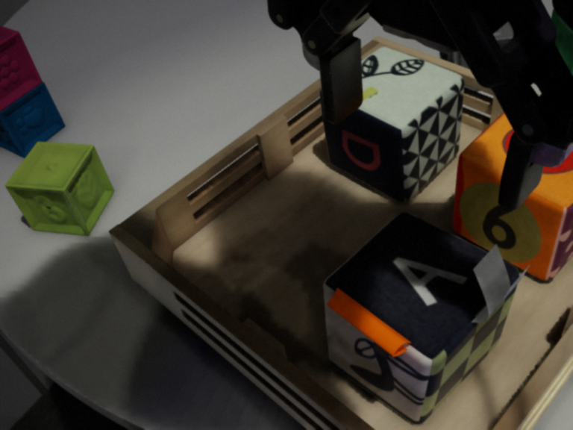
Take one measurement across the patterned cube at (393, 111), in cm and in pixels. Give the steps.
Actual size ~ 10.3 cm
Edges: (358, 179), (421, 59)
Apparent size = sqrt((421 - 358)**2 + (179 - 59)**2) = 136 px
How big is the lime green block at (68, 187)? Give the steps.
Actual size ~ 8.6 cm
Edges: (6, 182), (113, 192)
Apparent size = sqrt((113 - 6)**2 + (192 - 182)**2) = 107 px
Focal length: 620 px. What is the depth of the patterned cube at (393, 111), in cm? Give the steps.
Depth = focal length * actual size / apparent size = 620 * 10.3 / 136 = 47.0 cm
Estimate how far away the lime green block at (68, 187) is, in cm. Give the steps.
Depth = focal length * actual size / apparent size = 620 * 8.6 / 107 = 49.8 cm
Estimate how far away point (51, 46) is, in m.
0.731
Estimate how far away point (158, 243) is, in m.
0.436
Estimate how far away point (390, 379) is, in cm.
34.3
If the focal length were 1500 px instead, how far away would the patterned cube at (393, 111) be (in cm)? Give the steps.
Depth = focal length * actual size / apparent size = 1500 * 10.3 / 136 = 113.6 cm
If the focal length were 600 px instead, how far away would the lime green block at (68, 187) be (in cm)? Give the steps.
Depth = focal length * actual size / apparent size = 600 * 8.6 / 107 = 48.2 cm
